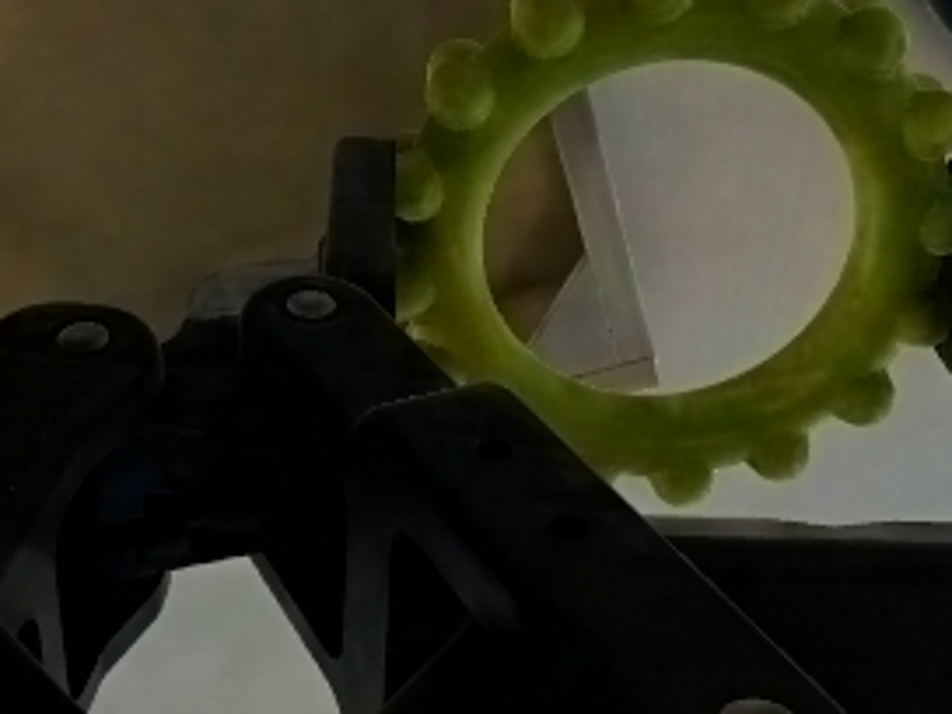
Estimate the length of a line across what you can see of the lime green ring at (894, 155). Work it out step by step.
Actual size ≈ 6.2 cm
Opposite edges: (449, 42), (902, 347)
Apparent size = √((902 − 449)² + (347 − 42)²) = 546 px
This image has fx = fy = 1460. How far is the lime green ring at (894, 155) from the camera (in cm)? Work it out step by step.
Depth = focal length × actual size / apparent size = 1460 × 6.2 / 546 = 16.6 cm
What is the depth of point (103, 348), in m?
0.116
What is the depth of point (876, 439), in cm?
41.7
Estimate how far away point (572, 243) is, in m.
0.383
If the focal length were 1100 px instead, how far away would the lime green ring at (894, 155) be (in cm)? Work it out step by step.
Depth = focal length × actual size / apparent size = 1100 × 6.2 / 546 = 12.5 cm
